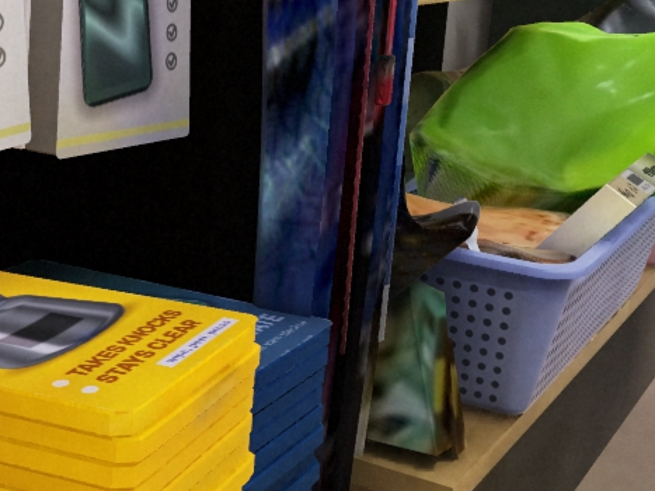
Estimate the camera's range to the spot at (x=570, y=282). Round it.
Answer:
75 centimeters.
The spot at (x=68, y=435) or the spot at (x=41, y=77): which one is nearer the camera?
Answer:
The spot at (x=68, y=435).
Of the two, the spot at (x=401, y=270) and the spot at (x=644, y=211), which is closest to the camera?
Answer:
The spot at (x=401, y=270).
